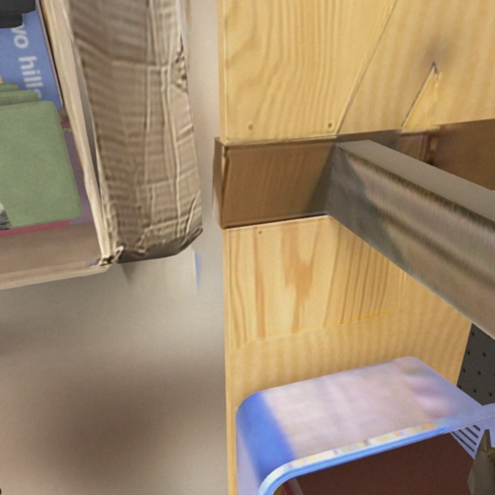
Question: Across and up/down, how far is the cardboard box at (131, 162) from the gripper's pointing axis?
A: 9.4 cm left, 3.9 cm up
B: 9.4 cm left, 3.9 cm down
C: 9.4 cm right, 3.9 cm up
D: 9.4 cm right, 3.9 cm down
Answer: B

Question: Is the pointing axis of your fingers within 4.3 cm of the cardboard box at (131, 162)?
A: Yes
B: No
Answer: B

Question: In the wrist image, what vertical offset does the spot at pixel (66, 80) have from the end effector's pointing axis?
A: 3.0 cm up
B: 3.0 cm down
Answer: A

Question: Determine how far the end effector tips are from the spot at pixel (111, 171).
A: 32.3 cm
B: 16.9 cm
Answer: A

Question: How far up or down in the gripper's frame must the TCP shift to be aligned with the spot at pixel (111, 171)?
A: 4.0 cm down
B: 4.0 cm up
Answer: A

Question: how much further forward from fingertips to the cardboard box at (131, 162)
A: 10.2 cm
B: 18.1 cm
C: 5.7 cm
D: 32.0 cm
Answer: D

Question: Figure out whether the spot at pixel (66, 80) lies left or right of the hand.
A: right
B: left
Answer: B

